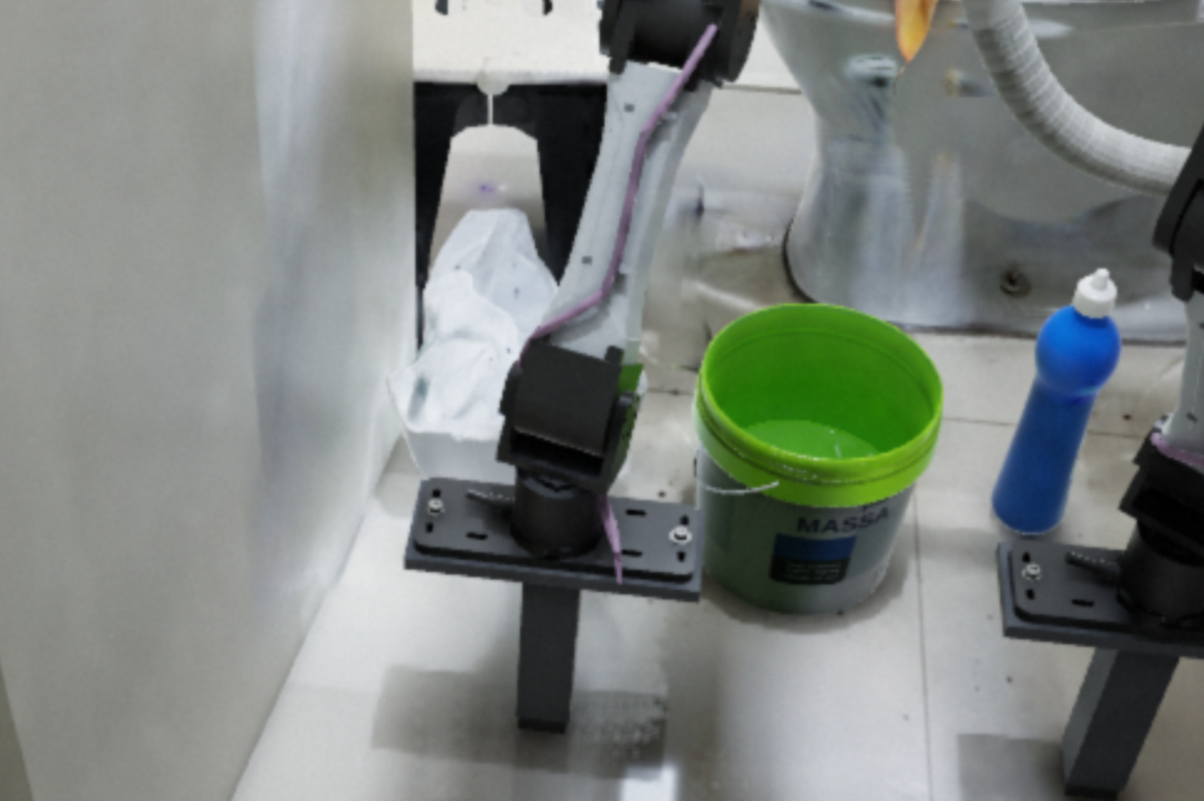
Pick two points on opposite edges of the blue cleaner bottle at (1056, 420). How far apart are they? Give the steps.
Actual span: about 5.4 cm
Opposite edges: (1022, 409), (1087, 431)
Apparent span = sqrt((1087 - 1022)^2 + (431 - 409)^2) = 69 px
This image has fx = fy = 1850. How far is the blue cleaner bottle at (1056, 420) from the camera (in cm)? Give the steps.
Distance from the camera = focal length * actual span / apparent span = 1850 * 5.4 / 69 = 144.8 cm
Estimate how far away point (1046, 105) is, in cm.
126.1
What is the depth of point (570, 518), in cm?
127.6
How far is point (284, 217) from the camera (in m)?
1.262
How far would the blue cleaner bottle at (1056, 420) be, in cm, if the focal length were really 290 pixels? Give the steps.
Distance from the camera = focal length * actual span / apparent span = 290 * 5.4 / 69 = 22.7 cm
